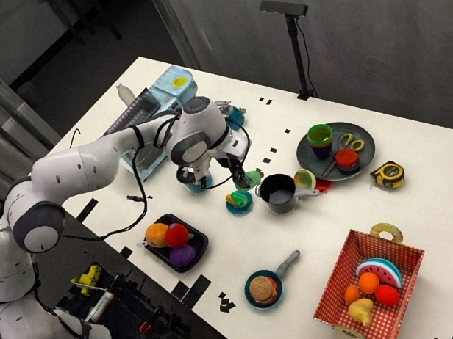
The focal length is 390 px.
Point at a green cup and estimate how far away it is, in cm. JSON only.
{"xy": [318, 137], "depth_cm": 132.9}
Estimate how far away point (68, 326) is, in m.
1.11
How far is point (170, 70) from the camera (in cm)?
166.5
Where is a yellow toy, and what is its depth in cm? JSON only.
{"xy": [356, 310], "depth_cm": 97.6}
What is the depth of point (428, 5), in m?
1.42
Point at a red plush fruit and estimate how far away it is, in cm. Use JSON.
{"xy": [175, 237], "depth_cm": 127.6}
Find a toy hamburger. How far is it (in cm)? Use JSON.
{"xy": [264, 294], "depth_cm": 110.0}
